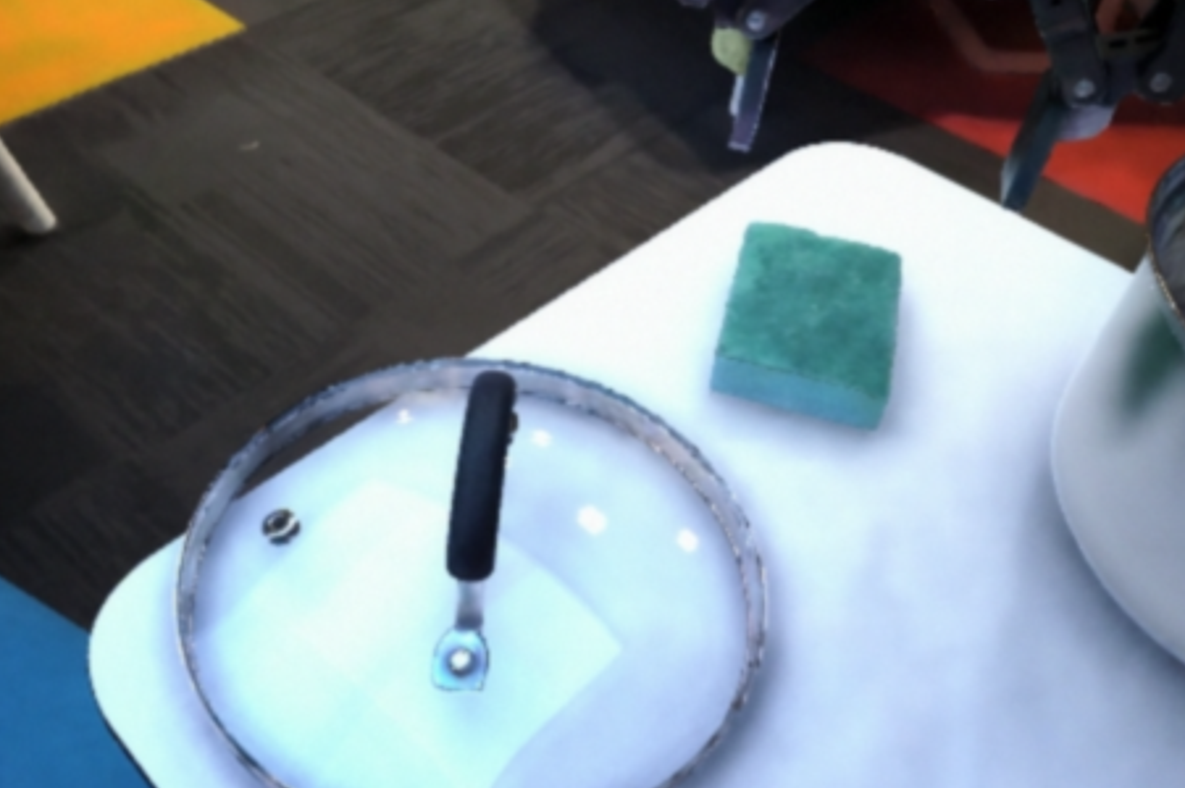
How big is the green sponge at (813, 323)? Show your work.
Actual size ≈ 6.1 cm
Endpoints: (726, 302), (895, 344)
Size in the image = sqrt((895 - 726)^2 + (344 - 302)^2) = 174 px
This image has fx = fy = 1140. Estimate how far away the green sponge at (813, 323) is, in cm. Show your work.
Depth = focal length * actual size / size in the image = 1140 * 6.1 / 174 = 40.0 cm
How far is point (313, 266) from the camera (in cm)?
136.6
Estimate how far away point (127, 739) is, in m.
0.296
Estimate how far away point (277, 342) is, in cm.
127.5
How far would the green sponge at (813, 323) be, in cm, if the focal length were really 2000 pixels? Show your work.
Depth = focal length * actual size / size in the image = 2000 * 6.1 / 174 = 70.1 cm
